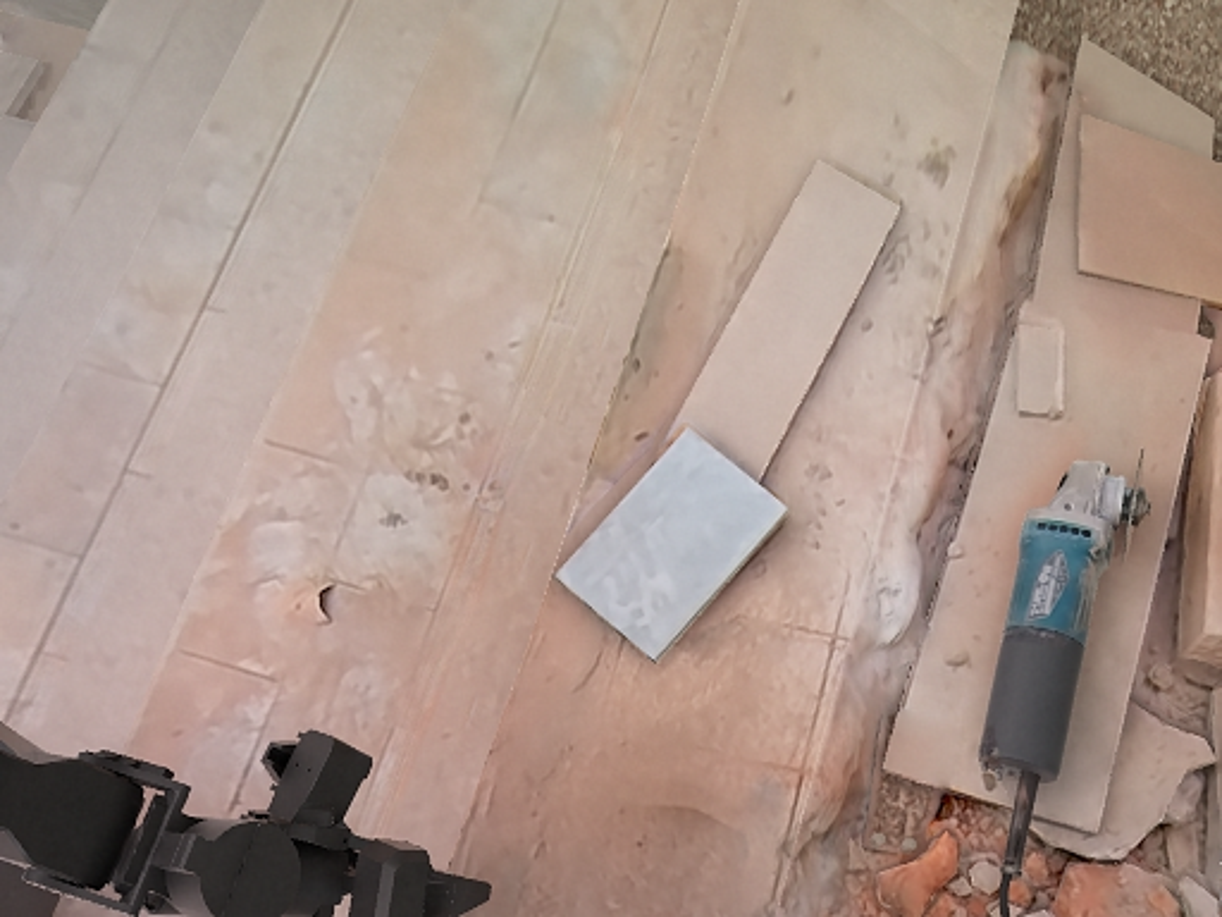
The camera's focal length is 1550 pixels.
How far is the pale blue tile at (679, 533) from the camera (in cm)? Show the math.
True span ≈ 15.5 cm
Edge pixels: (605, 620), (737, 467)
Span in pixels = sqrt((737 - 605)^2 + (620 - 467)^2) = 202 px
Distance from the camera = focal length * true span / span in pixels = 1550 * 15.5 / 202 = 118.9 cm
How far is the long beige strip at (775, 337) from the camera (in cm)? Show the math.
True span ≈ 8.1 cm
Edge pixels: (732, 314), (820, 362)
Span in pixels = sqrt((820 - 732)^2 + (362 - 314)^2) = 100 px
Distance from the camera = focal length * true span / span in pixels = 1550 * 8.1 / 100 = 125.5 cm
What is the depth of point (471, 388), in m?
1.408
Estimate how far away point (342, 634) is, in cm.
131.4
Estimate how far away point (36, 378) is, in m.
1.842
